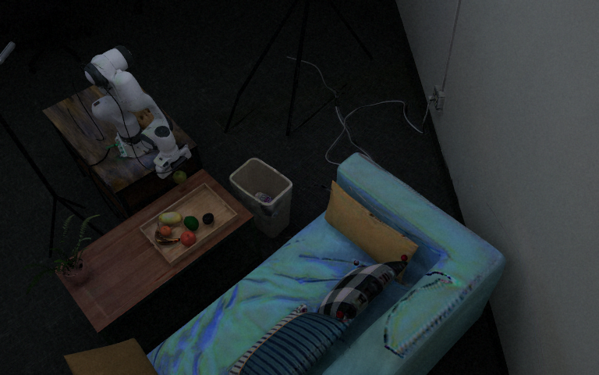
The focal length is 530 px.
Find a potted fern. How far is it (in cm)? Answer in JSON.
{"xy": [74, 272], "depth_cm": 247.8}
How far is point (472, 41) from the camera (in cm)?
262.4
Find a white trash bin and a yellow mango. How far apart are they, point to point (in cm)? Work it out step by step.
White trash bin: pixel (242, 180), depth ≈ 307.3 cm
Yellow mango: pixel (166, 219), depth ≈ 265.3 cm
Gap across the image ≈ 39.0 cm
Depth gap = 307.3 - 265.3 = 42.0 cm
Total distance = √(gap across the image² + depth gap²) = √(39.0² + 42.0²) = 57.3 cm
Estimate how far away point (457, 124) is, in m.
2.995
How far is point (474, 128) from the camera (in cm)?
270.4
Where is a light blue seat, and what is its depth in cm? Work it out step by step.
Location: (308, 258)
Opposite edges: (169, 372), (334, 239)
Apparent size = √((334 - 169)² + (372 - 239)²) = 212 px
Physical size ≈ 95.7 cm
Depth = focal length × physical size / apparent size = 530 × 95.7 / 212 = 239.2 cm
